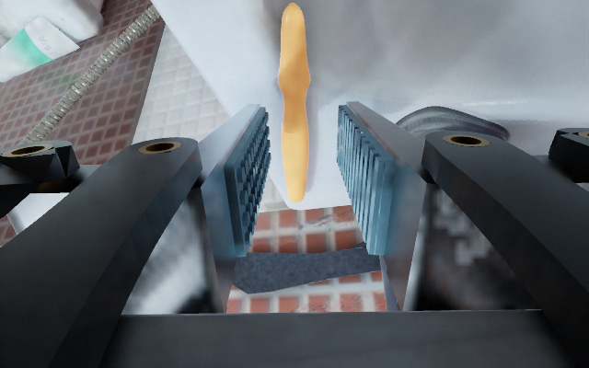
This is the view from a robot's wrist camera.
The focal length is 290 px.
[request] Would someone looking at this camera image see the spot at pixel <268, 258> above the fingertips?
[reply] No.
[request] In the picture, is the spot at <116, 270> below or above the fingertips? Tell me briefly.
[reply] In the picture, the spot at <116, 270> is below the fingertips.
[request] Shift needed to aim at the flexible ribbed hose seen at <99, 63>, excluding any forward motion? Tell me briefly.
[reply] 9.1 inches to the left and 0.5 inches up, then it's aligned.
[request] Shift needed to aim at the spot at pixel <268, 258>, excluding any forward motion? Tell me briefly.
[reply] 0.9 inches to the left and 4.3 inches down, then it's aligned.
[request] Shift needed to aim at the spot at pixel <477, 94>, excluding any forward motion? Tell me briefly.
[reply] 2.9 inches to the right and 0.5 inches up, then it's aligned.
